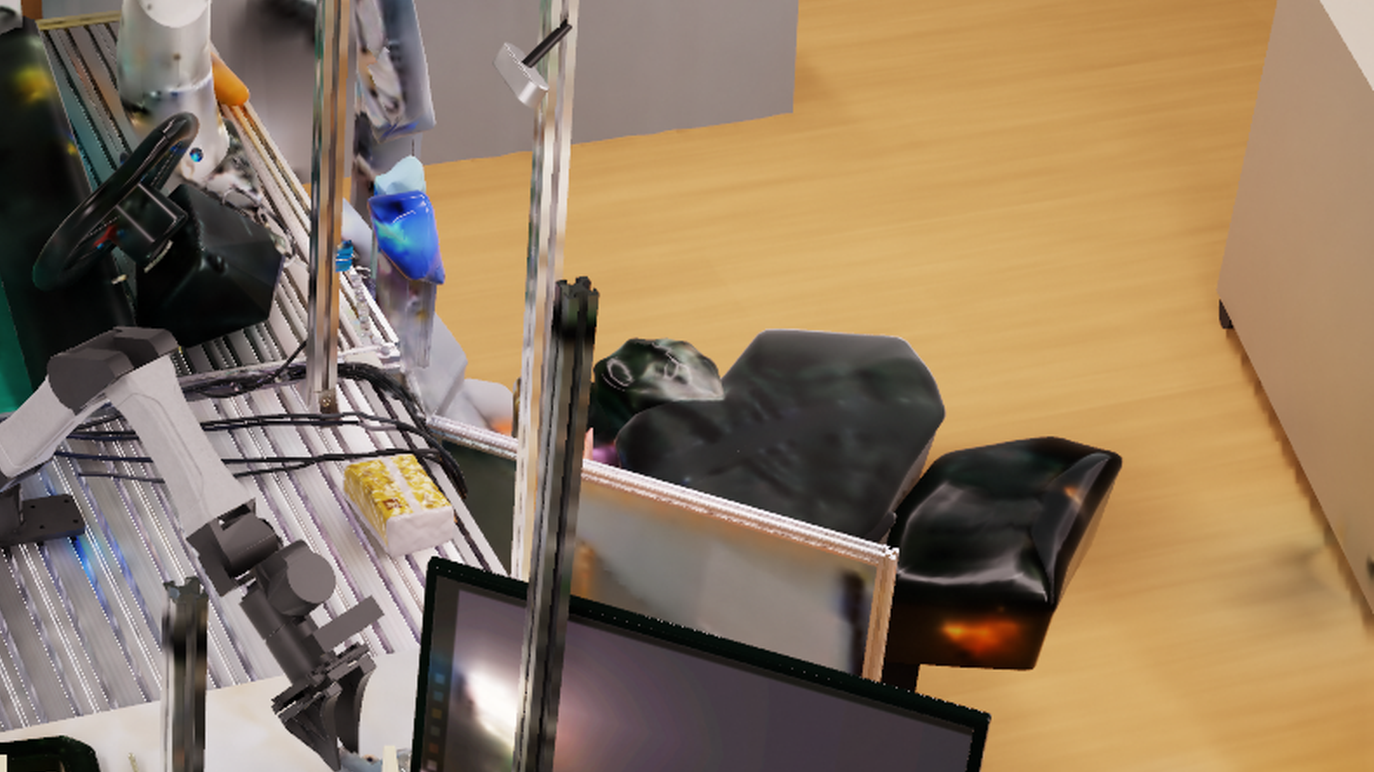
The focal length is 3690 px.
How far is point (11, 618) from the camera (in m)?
4.120
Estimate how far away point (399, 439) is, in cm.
444.8
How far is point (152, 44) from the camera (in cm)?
481.0
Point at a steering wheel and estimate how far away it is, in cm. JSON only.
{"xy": [193, 294], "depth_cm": 460.3}
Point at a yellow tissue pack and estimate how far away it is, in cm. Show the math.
Location: (380, 492)
Opposite edges: (367, 460), (432, 547)
Span in pixels = √((432 - 367)² + (547 - 460)²) = 109 px
Real span ≈ 13.2 cm
Distance = focal length × real span / span in pixels = 3690 × 13.2 / 109 = 446.9 cm
